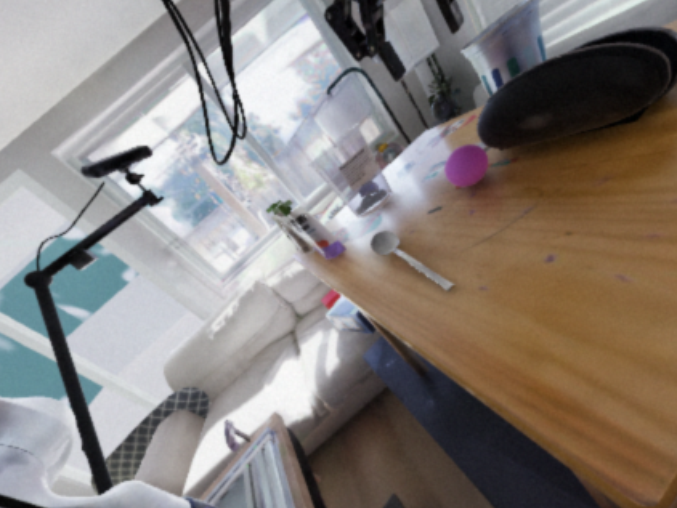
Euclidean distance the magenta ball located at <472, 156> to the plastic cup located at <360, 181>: 19.6 cm.
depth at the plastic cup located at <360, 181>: 46.0 cm.
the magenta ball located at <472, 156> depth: 30.3 cm.
